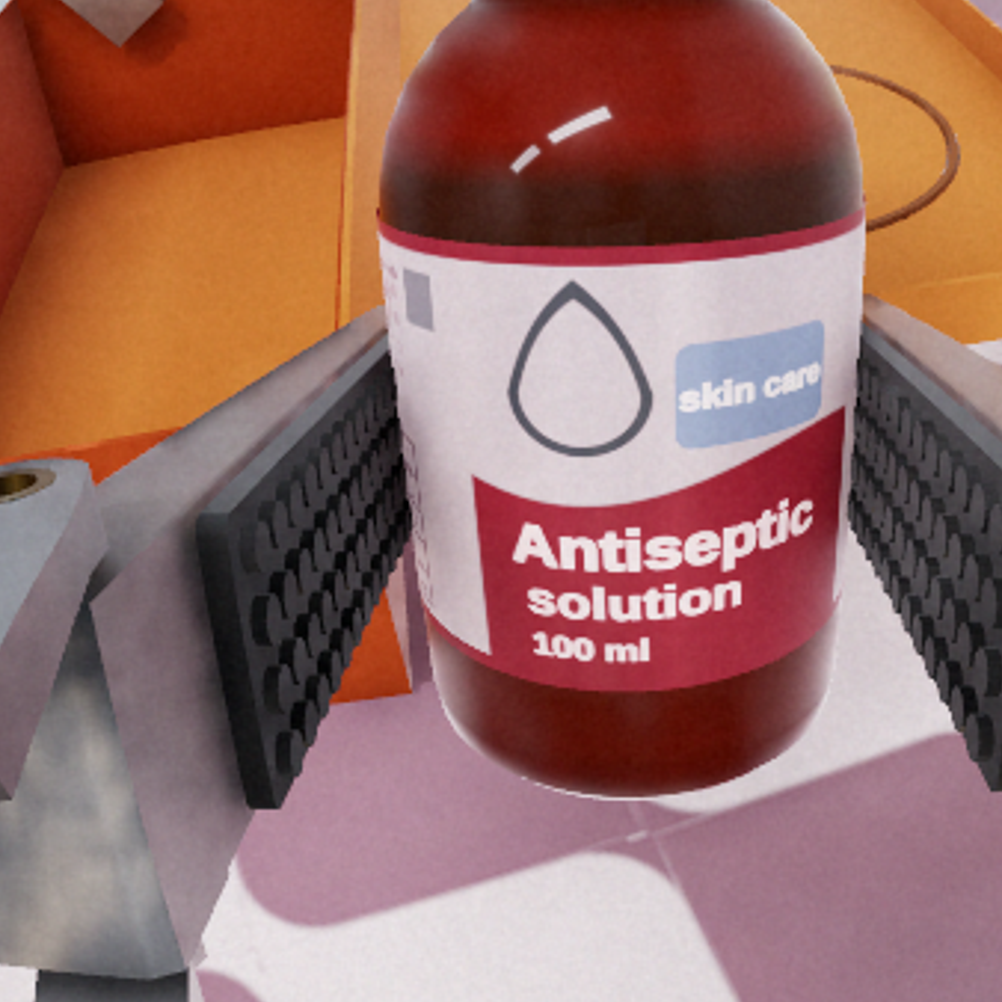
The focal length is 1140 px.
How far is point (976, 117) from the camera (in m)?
0.208
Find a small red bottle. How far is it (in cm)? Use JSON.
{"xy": [715, 271], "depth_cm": 8.7}
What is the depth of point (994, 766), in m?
0.070
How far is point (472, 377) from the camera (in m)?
0.093
